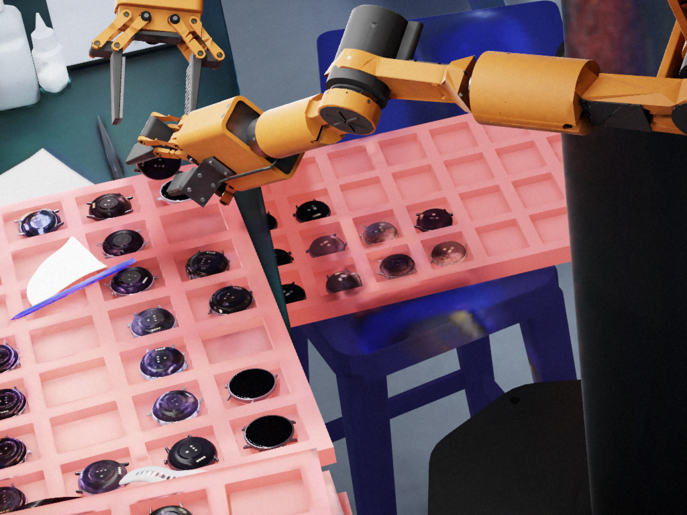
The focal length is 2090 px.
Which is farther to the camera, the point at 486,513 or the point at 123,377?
the point at 486,513

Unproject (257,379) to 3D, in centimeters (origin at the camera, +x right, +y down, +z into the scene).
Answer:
(-7.9, 11.2, 191.3)

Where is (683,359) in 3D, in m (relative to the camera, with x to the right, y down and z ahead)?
(0.333, 0.100, 2.049)

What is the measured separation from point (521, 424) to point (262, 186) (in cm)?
49.4

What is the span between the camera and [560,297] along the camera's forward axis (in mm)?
2488

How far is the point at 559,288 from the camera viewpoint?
2500 millimetres

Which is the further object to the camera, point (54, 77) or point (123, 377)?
point (54, 77)

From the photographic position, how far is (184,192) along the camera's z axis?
1882 millimetres

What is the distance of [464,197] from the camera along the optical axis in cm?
259.7

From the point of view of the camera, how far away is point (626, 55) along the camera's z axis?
6.084 feet

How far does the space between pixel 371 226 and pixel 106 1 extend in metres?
0.431

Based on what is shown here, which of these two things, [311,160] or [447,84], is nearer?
[447,84]

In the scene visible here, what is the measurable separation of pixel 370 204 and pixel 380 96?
2.936 feet

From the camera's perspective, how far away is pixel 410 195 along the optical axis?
262.2cm

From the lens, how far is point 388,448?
248.8cm

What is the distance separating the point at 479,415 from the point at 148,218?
0.520 metres

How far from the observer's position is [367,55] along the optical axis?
171.6 centimetres
